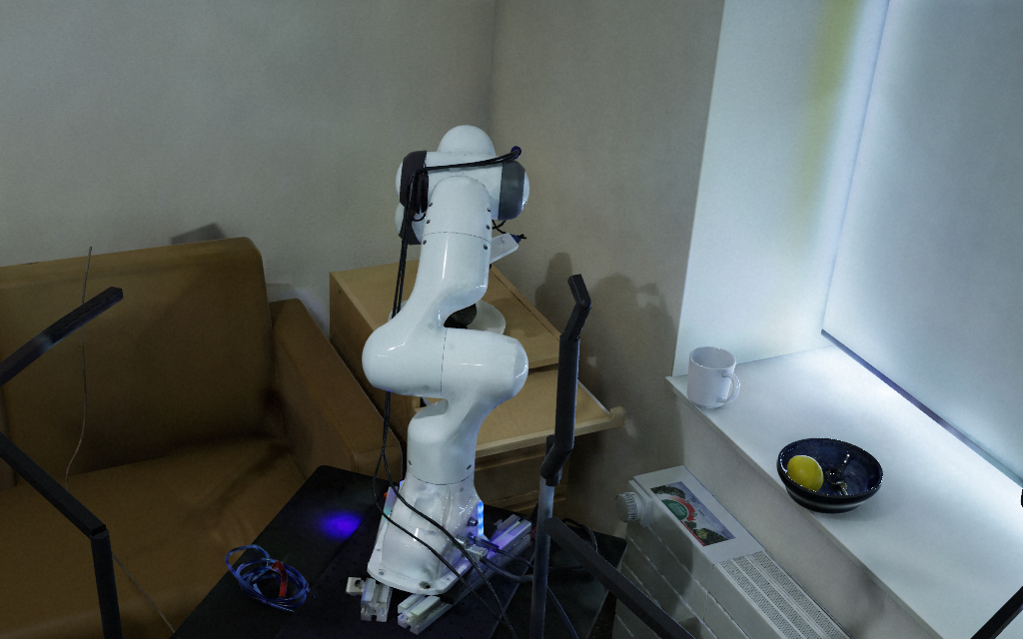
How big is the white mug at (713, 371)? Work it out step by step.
Physical span ≈ 12.5 cm
Edge pixels: (713, 346), (713, 407)
Apparent span = 407 - 346 = 61 px
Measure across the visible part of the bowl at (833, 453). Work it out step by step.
Physical span ≈ 19.1 cm
Edge pixels: (779, 475), (882, 475)
Apparent span = 882 - 779 = 103 px
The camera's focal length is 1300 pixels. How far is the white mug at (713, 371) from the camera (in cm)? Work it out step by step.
Distance from the camera = focal length · physical span / apparent span = 1300 · 12.5 / 61 = 266.4 cm
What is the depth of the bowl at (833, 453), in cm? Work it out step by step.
Distance from the camera = focal length · physical span / apparent span = 1300 · 19.1 / 103 = 241.1 cm
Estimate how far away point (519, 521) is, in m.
2.307
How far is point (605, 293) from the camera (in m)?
2.922
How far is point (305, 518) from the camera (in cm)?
228.4
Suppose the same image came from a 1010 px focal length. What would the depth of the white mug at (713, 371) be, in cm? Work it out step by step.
Distance from the camera = focal length · physical span / apparent span = 1010 · 12.5 / 61 = 207.0 cm
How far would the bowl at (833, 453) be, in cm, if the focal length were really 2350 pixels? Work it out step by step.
Distance from the camera = focal length · physical span / apparent span = 2350 · 19.1 / 103 = 435.8 cm
